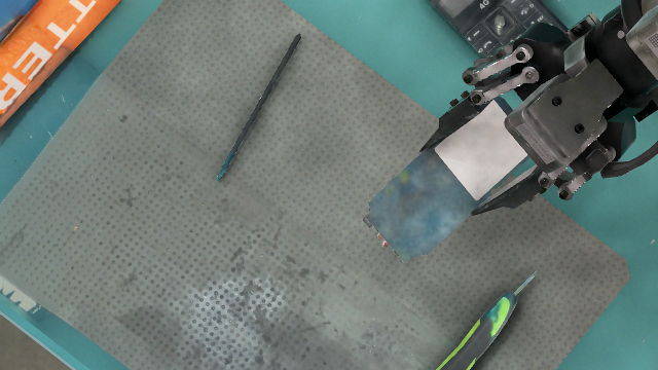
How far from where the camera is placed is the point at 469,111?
1511 millimetres

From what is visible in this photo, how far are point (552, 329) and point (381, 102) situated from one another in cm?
18.6

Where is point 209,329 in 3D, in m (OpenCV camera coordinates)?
(-0.077, 0.093, 1.613)

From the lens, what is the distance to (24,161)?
163.9 centimetres

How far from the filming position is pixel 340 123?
1643 millimetres

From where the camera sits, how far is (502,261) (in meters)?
1.622

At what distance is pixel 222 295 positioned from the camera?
1618 millimetres

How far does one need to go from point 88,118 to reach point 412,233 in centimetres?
24.4

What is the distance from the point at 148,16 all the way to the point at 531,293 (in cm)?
31.1

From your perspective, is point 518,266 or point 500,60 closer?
point 500,60

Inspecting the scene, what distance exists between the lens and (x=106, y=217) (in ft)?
5.346

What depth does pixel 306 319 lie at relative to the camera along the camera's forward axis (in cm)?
161.4

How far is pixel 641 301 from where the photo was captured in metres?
1.617

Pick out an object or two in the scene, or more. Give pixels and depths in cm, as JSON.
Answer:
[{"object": "black pry stick", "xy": [225, 163], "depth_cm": 163.3}]

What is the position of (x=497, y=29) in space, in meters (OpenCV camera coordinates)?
(0.110, -0.102, 1.642)

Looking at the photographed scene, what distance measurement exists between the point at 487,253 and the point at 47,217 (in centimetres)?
28.6
